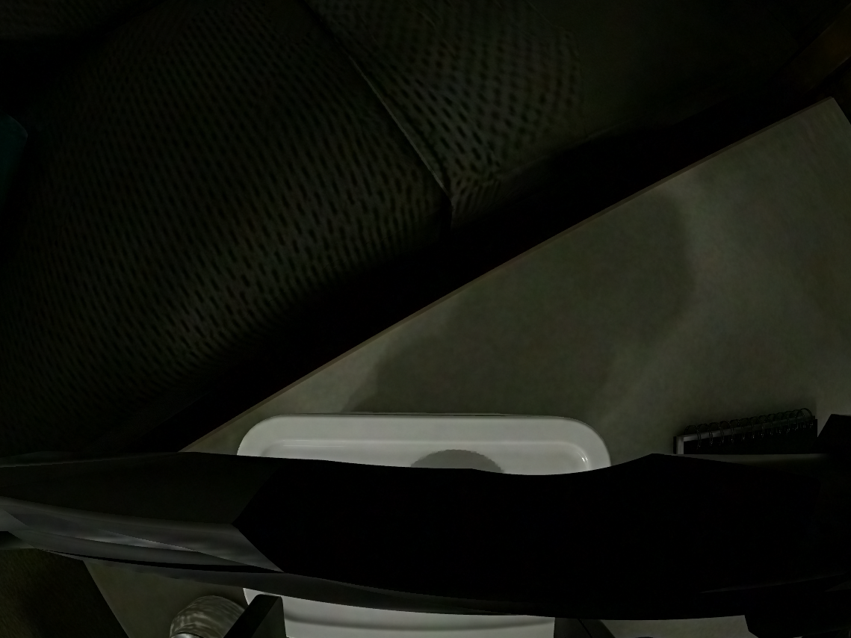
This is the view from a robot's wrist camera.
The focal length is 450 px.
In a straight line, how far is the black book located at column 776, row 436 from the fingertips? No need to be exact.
15 inches
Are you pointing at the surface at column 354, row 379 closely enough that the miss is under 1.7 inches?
no
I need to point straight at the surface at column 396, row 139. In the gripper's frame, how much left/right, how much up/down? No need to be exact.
1 inch left, then 13 inches up
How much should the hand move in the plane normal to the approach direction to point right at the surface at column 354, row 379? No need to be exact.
2 inches left, then 3 inches up
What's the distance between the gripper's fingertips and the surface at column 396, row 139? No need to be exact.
17 inches
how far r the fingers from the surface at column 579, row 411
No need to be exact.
10 inches
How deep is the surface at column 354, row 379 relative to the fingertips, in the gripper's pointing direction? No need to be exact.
8 inches
